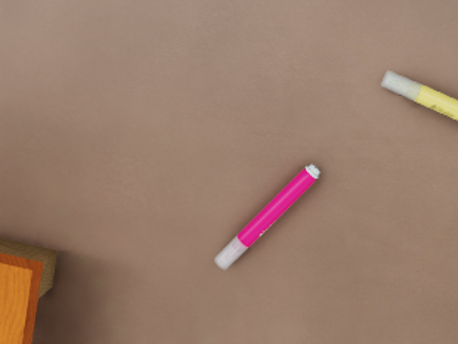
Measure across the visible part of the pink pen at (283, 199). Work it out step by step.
Real size ≈ 10.0 cm
Opposite edges: (242, 242), (315, 168)
Size in pixels = sqrt((315 - 242)^2 + (242 - 168)^2) = 104 px
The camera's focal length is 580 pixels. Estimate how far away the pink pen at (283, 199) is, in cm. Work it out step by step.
Distance = focal length * real size / size in pixels = 580 * 10.0 / 104 = 55.8 cm
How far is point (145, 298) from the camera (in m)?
0.588
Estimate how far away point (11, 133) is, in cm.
56.9
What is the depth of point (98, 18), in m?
0.545
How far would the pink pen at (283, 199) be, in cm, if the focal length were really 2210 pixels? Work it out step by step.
Distance = focal length * real size / size in pixels = 2210 * 10.0 / 104 = 212.5 cm
